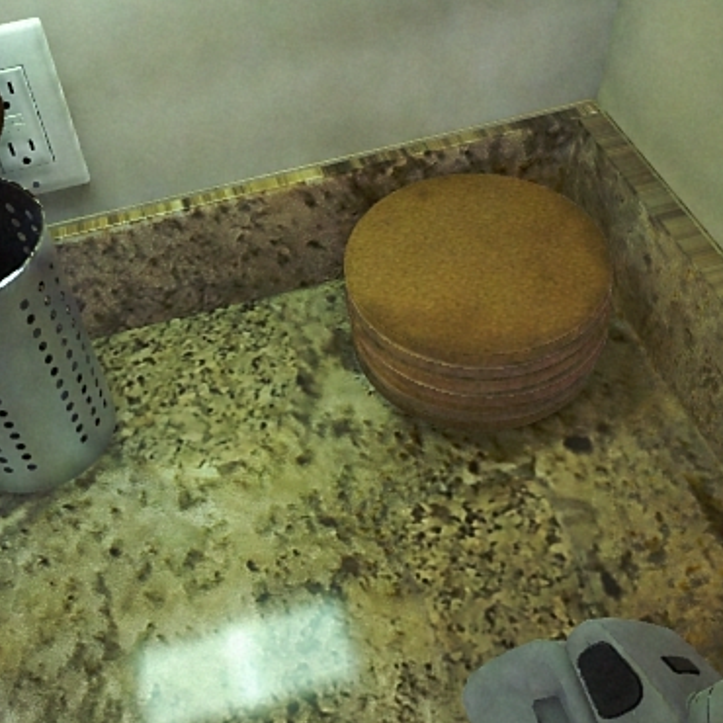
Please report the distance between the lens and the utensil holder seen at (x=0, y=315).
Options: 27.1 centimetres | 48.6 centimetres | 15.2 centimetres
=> 48.6 centimetres
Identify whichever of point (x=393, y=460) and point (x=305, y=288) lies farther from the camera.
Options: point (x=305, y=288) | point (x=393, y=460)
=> point (x=305, y=288)
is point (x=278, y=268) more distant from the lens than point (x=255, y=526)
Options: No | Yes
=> Yes
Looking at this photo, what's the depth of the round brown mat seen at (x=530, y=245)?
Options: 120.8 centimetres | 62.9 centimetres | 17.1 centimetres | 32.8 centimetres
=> 62.9 centimetres
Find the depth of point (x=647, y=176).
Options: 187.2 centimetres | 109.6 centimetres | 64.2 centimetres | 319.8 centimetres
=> 64.2 centimetres
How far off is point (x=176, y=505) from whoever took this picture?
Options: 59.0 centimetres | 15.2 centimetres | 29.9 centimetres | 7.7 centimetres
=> 59.0 centimetres
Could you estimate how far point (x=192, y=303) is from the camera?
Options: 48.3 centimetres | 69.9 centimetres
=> 69.9 centimetres
